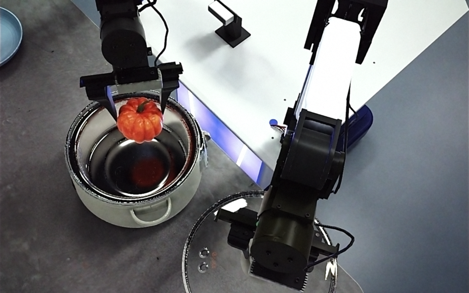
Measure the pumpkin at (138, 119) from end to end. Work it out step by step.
Actual span: about 7.6 cm
Edge pixels: (123, 134), (156, 105)
Span in pixels = sqrt((156 - 123)^2 + (134 - 105)^2) = 44 px
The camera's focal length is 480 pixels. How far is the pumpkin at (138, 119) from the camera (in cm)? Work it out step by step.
Depth = focal length * actual span / span in pixels = 480 * 7.6 / 44 = 82.9 cm
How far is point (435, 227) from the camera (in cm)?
179.3
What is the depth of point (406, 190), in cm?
185.6
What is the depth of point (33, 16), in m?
1.163
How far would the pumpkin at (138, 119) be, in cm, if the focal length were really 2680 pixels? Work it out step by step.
Depth = focal length * actual span / span in pixels = 2680 * 7.6 / 44 = 462.9 cm
